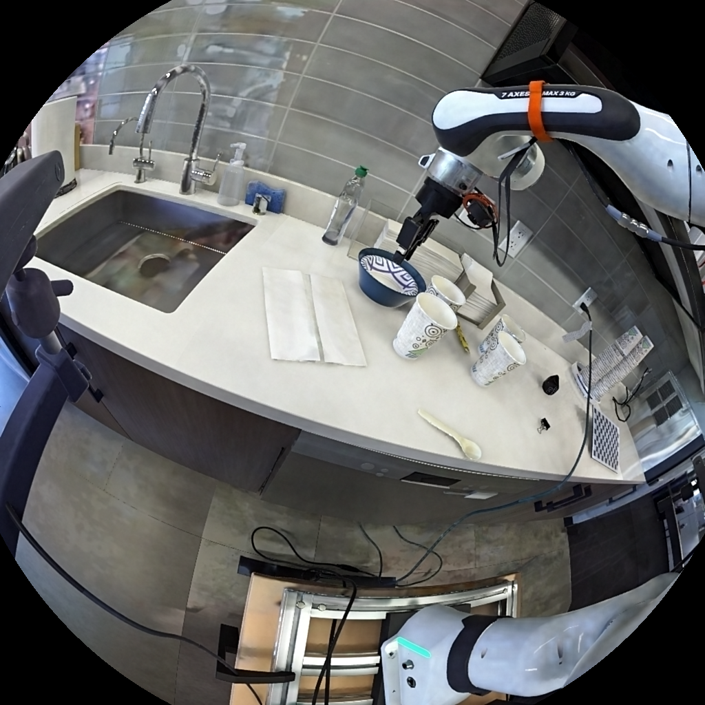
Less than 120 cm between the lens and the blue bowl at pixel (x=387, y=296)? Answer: yes
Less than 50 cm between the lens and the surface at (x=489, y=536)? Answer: no
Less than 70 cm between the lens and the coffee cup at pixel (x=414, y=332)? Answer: yes
